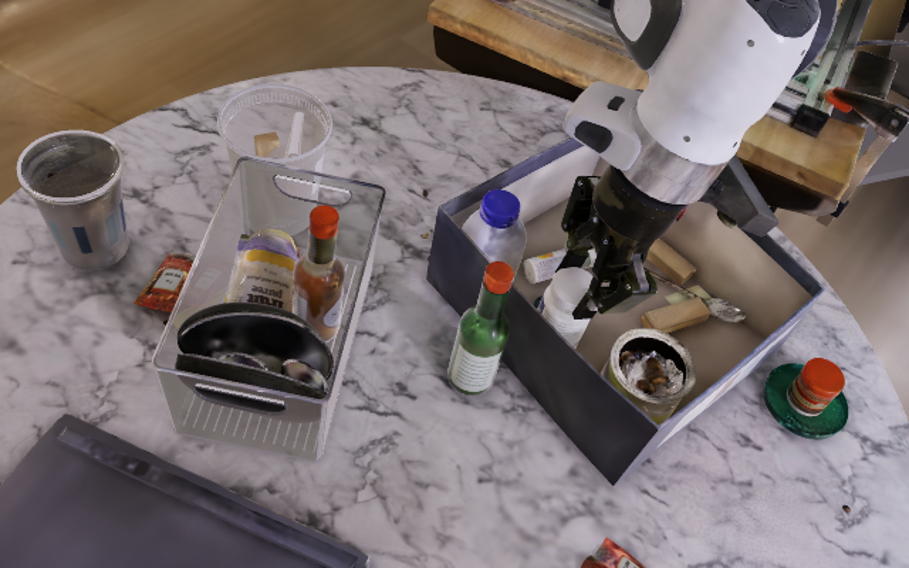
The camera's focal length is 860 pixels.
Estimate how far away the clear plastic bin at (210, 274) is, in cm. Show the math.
Physical span ≈ 28.0 cm
Edge pixels: (227, 444), (301, 169)
Span in the image = √((301 - 227)² + (444 - 169)²) = 285 px
Depth = focal length · physical span / span in the image = 860 · 28.0 / 285 = 84.5 cm
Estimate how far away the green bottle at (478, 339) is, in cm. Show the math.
Physical span ≈ 4.8 cm
Edge pixels: (457, 334), (505, 347)
Span in the image = √((505 - 457)² + (347 - 334)²) = 50 px
Depth = focal length · physical span / span in the image = 860 · 4.8 / 50 = 82.6 cm
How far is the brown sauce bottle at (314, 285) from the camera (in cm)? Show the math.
Physical span ≈ 4.8 cm
Edge pixels: (292, 283), (343, 288)
Span in the image = √((343 - 292)² + (288 - 283)²) = 51 px
Depth = focal length · physical span / span in the image = 860 · 4.8 / 51 = 80.9 cm
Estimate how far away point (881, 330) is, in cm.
201.0
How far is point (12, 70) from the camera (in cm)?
214.7
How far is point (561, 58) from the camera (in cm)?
116.6
